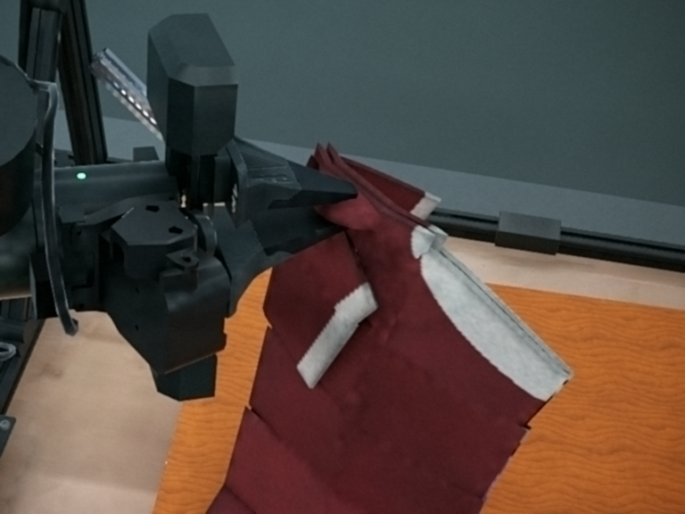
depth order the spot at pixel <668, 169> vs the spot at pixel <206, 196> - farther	The spot at pixel <668, 169>
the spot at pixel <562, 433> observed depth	93.4 centimetres
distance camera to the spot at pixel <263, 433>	77.6 centimetres
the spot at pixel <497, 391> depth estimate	61.0 centimetres
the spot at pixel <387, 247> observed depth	58.8 centimetres
